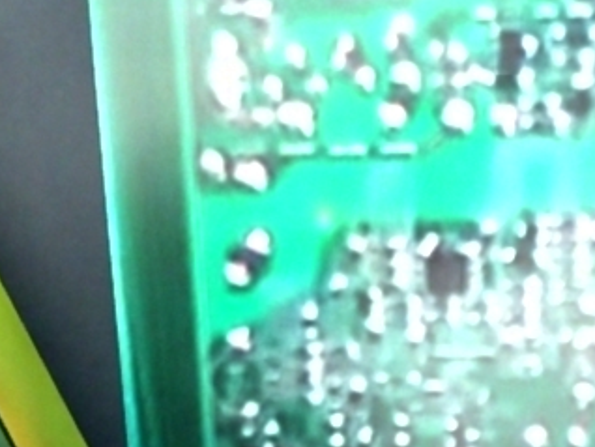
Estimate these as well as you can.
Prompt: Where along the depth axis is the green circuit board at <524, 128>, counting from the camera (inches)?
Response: Roughly 3.7 inches.

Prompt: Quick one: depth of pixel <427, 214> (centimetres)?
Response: I'd estimate 9.7 centimetres.

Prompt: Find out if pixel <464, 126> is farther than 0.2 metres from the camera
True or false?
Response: false

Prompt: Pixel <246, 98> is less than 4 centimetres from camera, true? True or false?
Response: false

